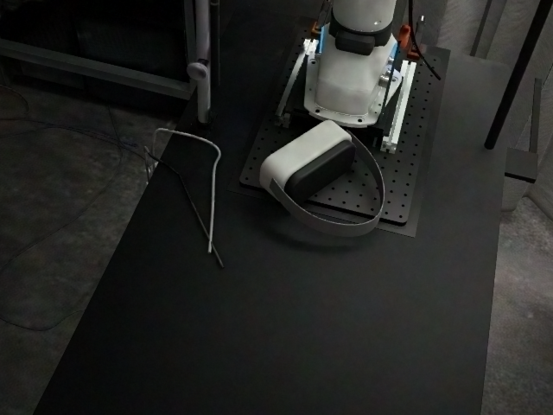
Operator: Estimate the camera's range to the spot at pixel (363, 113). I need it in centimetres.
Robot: 139 centimetres.
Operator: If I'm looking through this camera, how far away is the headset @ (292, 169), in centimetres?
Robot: 127 centimetres.
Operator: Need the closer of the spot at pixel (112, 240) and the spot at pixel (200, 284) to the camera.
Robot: The spot at pixel (200, 284).
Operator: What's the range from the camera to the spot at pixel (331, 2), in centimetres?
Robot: 162 centimetres.
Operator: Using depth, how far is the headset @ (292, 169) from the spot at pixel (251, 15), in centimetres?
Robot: 53 centimetres.
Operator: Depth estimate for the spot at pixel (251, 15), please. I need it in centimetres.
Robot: 165 centimetres.
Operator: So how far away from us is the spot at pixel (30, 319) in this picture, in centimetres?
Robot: 233 centimetres.
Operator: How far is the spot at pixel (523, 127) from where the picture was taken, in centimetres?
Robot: 233 centimetres.
